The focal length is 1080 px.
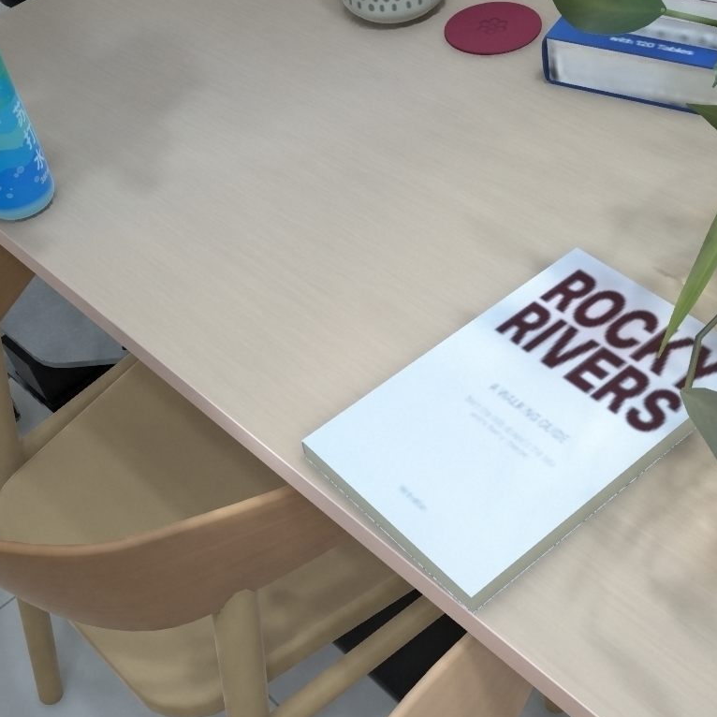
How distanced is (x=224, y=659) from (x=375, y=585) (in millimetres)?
175

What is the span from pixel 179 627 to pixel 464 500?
449 millimetres

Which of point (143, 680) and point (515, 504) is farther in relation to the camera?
point (143, 680)

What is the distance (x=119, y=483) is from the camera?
1096 mm

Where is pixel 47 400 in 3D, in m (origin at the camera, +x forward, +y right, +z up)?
(1.596, -0.455, -0.062)

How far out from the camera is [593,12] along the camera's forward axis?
529 millimetres

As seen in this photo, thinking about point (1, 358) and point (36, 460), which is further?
point (36, 460)

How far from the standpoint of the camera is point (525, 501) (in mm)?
604

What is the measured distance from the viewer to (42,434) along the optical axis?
3.892ft

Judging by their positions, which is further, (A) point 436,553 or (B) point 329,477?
(B) point 329,477

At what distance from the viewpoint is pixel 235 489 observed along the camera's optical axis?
1068 millimetres

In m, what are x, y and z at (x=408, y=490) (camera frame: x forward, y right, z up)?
(0.622, 0.029, -0.076)

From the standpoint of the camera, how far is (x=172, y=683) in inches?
36.56

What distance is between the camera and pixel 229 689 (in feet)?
2.836

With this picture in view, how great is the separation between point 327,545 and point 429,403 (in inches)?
7.68

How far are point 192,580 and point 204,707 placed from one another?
0.221 meters

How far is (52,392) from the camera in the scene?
1594 mm
